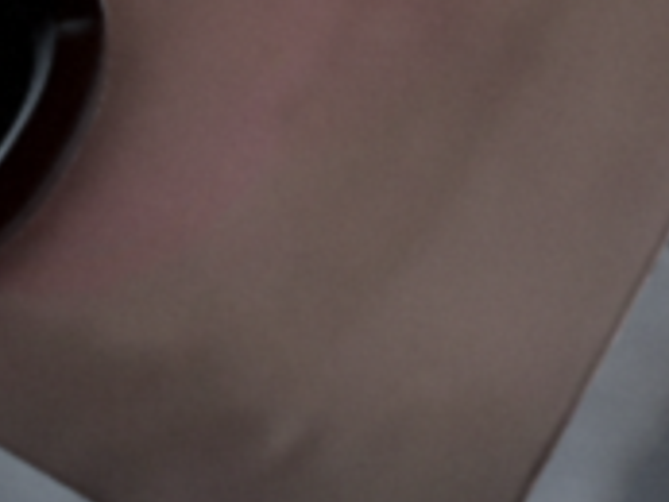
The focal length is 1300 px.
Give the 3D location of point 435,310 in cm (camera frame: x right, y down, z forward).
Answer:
(2.5, 1.5, 33.3)

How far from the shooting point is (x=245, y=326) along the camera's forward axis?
0.328 metres

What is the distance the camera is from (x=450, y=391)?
33.0 cm

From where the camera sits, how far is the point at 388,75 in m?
0.343

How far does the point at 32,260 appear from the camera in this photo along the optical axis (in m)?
0.327

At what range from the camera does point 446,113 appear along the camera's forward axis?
342 millimetres

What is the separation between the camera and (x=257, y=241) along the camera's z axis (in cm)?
33.2

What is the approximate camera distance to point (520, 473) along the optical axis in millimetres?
328

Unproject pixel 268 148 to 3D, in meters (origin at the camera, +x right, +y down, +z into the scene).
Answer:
(-0.017, -0.026, 0.337)

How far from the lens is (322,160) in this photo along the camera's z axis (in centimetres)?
33.7

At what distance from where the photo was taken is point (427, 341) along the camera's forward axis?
331 mm

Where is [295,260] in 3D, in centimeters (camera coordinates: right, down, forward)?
(-1.0, 0.2, 33.2)
